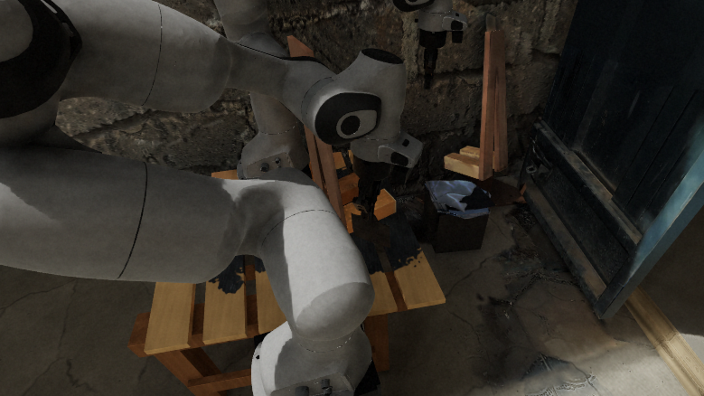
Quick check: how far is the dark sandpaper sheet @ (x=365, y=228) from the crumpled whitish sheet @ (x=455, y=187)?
About 62.4 centimeters, straight-line.
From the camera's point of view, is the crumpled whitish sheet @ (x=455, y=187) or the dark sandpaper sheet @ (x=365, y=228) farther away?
I'd go with the crumpled whitish sheet.
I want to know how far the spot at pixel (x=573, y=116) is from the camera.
Roughly 114.2 centimeters.
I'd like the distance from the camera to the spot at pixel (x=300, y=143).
108.9 centimeters or so.
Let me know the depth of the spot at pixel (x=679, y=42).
Roughly 78.1 centimeters.
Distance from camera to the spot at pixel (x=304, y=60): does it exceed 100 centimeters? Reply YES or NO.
NO
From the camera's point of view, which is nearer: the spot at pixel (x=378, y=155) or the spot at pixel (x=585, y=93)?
The spot at pixel (x=378, y=155) is closer to the camera.
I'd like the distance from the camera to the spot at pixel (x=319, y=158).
It's 90.0 centimeters away.
